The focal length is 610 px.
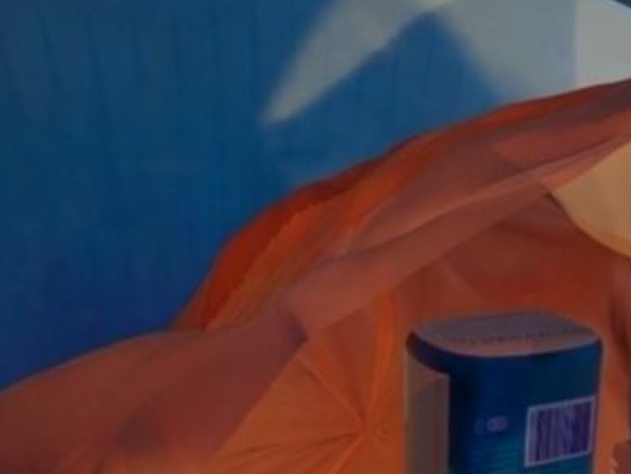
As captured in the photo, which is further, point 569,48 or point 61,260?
point 569,48

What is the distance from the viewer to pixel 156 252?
0.605ft

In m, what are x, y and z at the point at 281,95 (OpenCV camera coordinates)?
(-0.010, -0.041, 0.187)

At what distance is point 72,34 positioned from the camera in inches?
6.80

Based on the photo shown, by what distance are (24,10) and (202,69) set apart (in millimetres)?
46

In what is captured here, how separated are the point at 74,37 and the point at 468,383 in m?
0.141

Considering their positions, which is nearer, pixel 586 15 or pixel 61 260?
pixel 61 260

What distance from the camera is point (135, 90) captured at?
0.584 feet

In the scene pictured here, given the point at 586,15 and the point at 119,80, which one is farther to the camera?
the point at 586,15

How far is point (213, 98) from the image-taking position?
0.183 metres

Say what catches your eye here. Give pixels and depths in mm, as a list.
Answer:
- blue container (495, 453): 172 mm

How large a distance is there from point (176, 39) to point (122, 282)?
7.0cm

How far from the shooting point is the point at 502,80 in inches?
8.02

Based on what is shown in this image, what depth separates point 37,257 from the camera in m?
0.177

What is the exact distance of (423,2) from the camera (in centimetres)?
19.4

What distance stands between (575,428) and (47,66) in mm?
181

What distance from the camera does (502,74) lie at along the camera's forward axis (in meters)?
0.203

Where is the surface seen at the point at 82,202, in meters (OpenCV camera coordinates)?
(-0.065, -0.009, 0.178)
